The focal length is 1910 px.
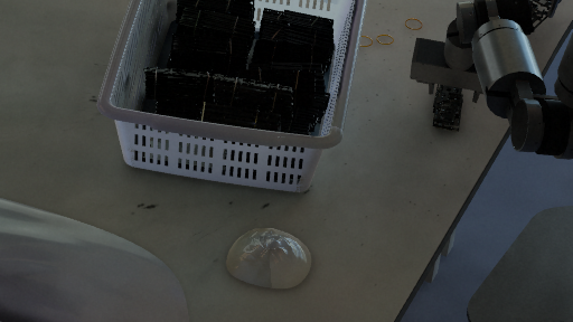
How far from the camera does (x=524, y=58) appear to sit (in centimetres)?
272.6

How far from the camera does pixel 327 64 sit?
3.19 meters

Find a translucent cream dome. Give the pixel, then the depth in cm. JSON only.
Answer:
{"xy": [278, 261], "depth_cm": 279.6}

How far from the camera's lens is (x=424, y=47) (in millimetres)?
3002

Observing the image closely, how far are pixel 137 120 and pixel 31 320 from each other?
0.37 m

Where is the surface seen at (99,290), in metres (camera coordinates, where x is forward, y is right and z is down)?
(2.748, -0.270, 0.186)

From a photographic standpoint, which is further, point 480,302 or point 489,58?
point 480,302

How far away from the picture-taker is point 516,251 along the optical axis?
3.47 metres

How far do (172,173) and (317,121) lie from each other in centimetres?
27.0

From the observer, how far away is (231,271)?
111.01 inches

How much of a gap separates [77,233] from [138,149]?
0.18 m

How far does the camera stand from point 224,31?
3117mm

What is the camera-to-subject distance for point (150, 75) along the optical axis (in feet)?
9.86

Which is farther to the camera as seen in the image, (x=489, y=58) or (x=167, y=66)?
(x=167, y=66)

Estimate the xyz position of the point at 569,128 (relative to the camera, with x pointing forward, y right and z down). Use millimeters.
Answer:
(2651, 392, -46)

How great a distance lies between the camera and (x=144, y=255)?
2.83 meters

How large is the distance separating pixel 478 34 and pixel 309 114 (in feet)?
1.22

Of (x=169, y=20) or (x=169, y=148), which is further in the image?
(x=169, y=20)
